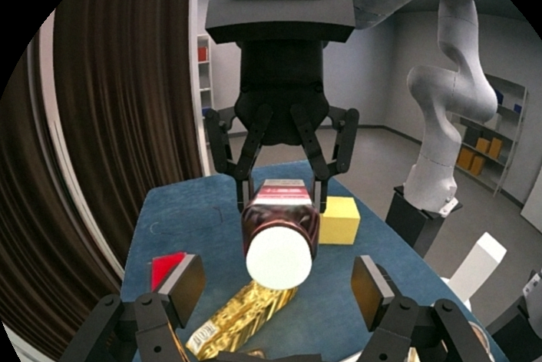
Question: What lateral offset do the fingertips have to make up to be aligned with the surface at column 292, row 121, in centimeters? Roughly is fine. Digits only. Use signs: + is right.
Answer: +1

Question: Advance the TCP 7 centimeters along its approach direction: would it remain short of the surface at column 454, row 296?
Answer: Yes

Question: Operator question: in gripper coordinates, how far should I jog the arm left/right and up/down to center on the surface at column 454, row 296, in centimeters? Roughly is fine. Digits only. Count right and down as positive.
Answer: +32, +18

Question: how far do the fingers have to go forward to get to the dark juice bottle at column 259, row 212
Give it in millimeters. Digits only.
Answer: 28

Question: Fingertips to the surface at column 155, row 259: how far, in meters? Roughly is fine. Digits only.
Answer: 0.34

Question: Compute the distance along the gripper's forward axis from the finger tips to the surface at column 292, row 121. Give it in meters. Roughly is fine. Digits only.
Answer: 0.08

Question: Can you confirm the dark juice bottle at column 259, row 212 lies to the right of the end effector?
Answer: No

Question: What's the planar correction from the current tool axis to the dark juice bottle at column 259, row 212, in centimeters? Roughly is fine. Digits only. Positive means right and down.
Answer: -1, -2

